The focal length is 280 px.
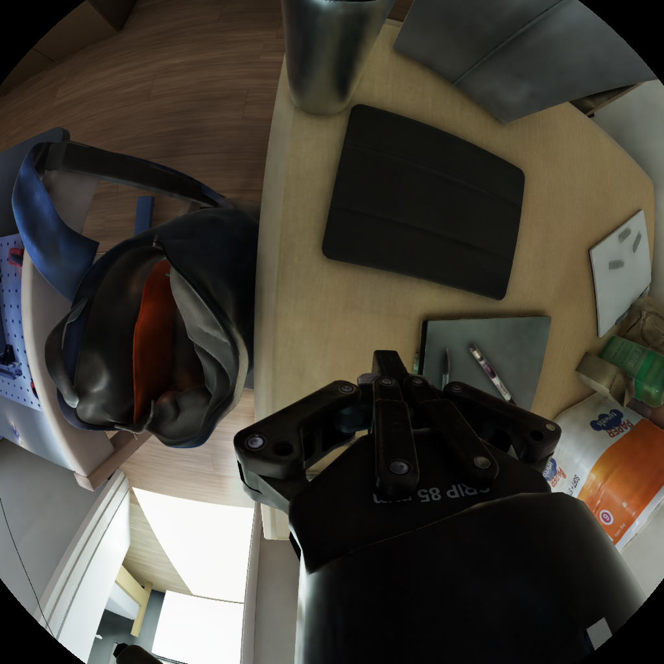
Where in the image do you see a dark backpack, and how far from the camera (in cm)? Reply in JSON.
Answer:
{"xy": [167, 358], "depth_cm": 39.9}

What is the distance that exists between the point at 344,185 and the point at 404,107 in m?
0.140

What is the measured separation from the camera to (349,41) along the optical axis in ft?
0.414

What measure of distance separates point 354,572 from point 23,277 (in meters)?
0.410

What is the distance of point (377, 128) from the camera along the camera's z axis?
26.3 centimetres

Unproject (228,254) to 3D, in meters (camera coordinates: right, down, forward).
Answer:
(-0.136, -0.102, 0.350)

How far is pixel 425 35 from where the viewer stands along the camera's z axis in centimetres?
18.5

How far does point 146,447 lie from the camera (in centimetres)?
121.7

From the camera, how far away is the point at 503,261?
1.052 ft

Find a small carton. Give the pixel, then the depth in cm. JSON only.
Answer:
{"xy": [602, 379], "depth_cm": 34.5}

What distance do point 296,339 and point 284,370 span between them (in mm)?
43

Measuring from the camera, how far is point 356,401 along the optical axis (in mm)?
114

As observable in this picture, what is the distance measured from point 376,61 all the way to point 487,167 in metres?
0.199

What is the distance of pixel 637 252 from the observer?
0.347 m

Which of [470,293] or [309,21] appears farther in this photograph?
[470,293]

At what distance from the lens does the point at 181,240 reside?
11.04 inches

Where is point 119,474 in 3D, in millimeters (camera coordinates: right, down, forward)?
(-1262, 849, 1211)

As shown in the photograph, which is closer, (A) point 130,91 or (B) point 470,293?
(B) point 470,293

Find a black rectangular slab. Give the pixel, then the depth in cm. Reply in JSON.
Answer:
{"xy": [384, 205], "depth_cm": 28.9}

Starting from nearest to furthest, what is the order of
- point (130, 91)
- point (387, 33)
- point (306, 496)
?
point (306, 496) → point (387, 33) → point (130, 91)

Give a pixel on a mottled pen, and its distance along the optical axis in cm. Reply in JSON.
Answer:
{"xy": [498, 382], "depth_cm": 35.3}
